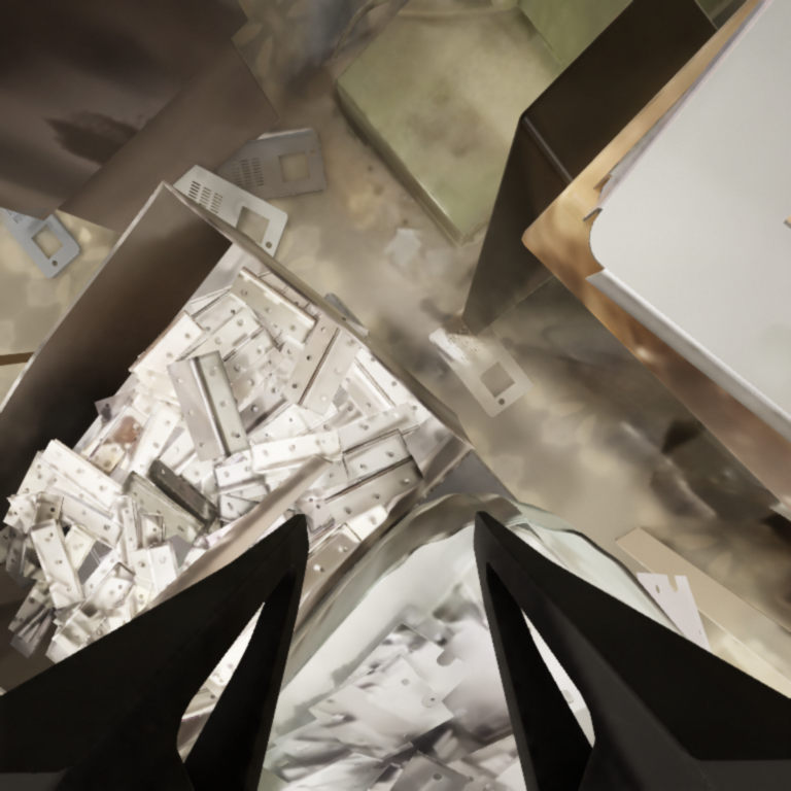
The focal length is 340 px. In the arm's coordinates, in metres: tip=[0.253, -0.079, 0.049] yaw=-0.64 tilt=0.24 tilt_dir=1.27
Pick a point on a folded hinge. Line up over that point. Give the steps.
Folded hinge: pixel (278, 305)
Going straight down, the gripper lands at: (408, 427)
Error right in the picture ≈ -0.097 m
Error up in the picture ≈ 0.090 m
Picture right, in the arm's axes = (cos(yaw), sin(yaw)) = (cos(-0.64), sin(-0.64)) = (0.802, -0.597)
Picture up, in the arm's axes = (-sin(yaw), cos(yaw)) = (0.597, 0.802)
Move = error right · picture right + error up · picture up = -0.097 · (0.802, -0.597) + 0.090 · (0.597, 0.802) = (-0.024, 0.130) m
Target = tip + move = (0.253, -0.079) + (-0.024, 0.130) = (0.229, 0.051) m
Length of the move = √((-0.024)² + 0.130²) = 0.132 m
Already lined up (within 0.02 m)? 0.132 ≥ 0.02, so no
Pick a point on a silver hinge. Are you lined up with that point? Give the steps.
Silver hinge: pixel (208, 391)
Going straight down, the gripper lands at: (408, 427)
Error right in the picture ≈ -0.137 m
Error up in the picture ≈ 0.029 m
Picture right, in the arm's axes = (cos(yaw), sin(yaw)) = (cos(-0.64), sin(-0.64)) = (0.802, -0.597)
Picture up, in the arm's axes = (-sin(yaw), cos(yaw)) = (0.597, 0.802)
Move = error right · picture right + error up · picture up = -0.137 · (0.802, -0.597) + 0.029 · (0.597, 0.802) = (-0.093, 0.105) m
Target = tip + move = (0.253, -0.079) + (-0.093, 0.105) = (0.160, 0.026) m
Length of the move = √((-0.093)² + 0.105²) = 0.140 m
Lined up (within 0.02 m)? 0.140 ≥ 0.02, so no
